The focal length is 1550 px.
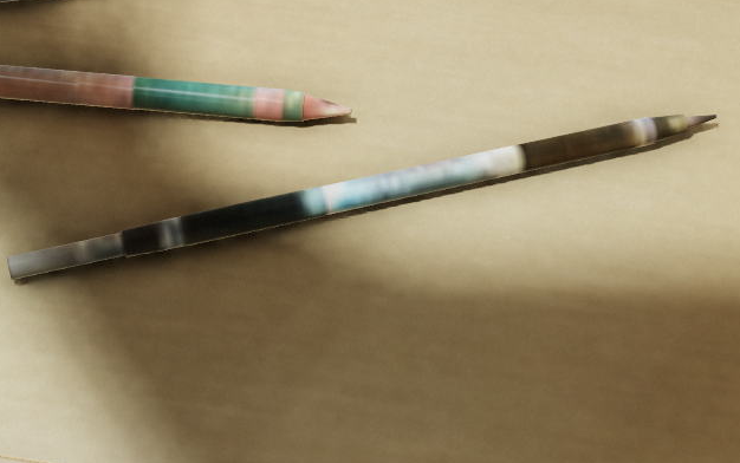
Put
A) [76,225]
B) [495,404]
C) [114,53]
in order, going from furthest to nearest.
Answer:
[114,53] → [76,225] → [495,404]

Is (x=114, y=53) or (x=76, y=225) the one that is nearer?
(x=76, y=225)

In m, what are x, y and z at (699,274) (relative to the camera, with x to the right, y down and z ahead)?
(0.087, 0.011, 0.412)

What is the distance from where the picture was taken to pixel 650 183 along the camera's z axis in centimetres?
42.9

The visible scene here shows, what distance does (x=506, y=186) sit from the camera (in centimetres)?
42.6

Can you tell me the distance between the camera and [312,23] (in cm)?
45.9

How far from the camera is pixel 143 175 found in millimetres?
424

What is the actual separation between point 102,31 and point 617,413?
0.613 ft

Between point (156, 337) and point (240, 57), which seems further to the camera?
point (240, 57)

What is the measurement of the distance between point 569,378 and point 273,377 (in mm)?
74

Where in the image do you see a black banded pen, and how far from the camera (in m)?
(335, 200), 0.413 m

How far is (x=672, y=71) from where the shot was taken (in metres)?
0.453

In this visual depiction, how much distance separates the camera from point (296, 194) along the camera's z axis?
41.2cm

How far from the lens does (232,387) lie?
0.386 metres

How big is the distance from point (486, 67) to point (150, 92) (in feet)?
0.319

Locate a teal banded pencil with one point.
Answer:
(141, 90)

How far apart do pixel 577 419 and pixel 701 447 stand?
31 millimetres

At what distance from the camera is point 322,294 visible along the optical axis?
0.403 meters

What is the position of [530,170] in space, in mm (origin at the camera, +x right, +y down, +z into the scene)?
(44, -17, 427)
